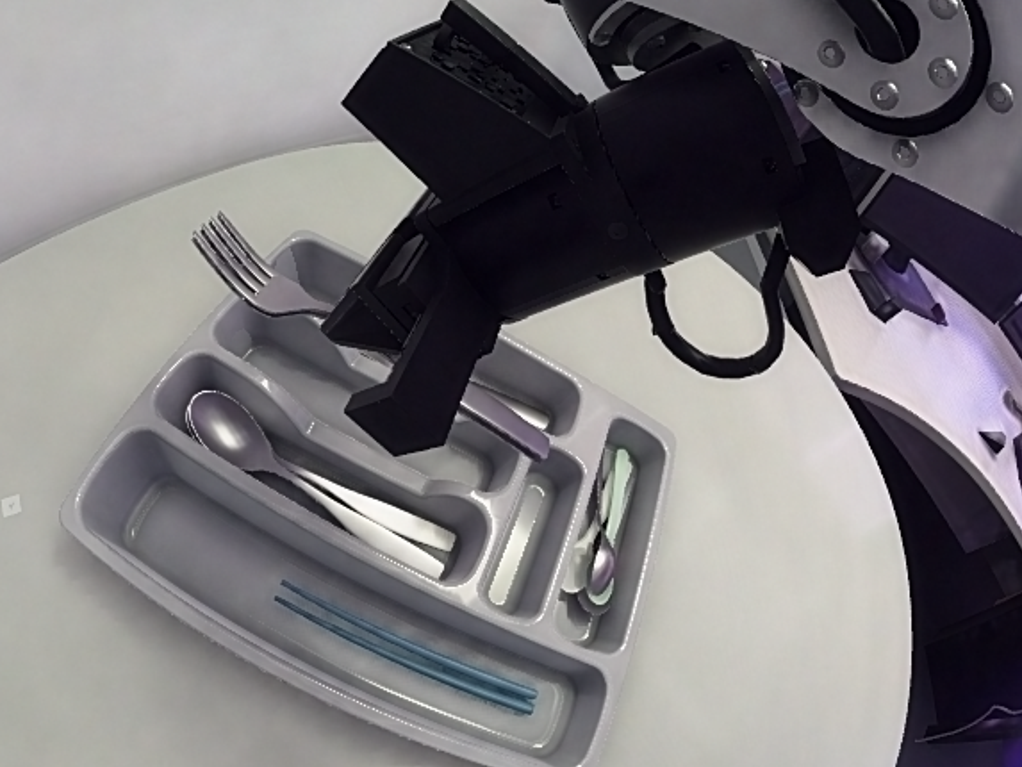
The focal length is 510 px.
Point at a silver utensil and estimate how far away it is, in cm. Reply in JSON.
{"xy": [430, 530], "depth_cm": 33.9}
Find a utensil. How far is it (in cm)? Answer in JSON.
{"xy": [600, 577], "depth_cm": 32.9}
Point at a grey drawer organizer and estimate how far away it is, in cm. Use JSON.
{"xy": [291, 382], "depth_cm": 37.1}
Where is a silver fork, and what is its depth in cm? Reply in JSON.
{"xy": [291, 298], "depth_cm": 22.7}
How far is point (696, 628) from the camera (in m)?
0.356
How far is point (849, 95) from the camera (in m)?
0.071
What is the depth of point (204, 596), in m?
0.270
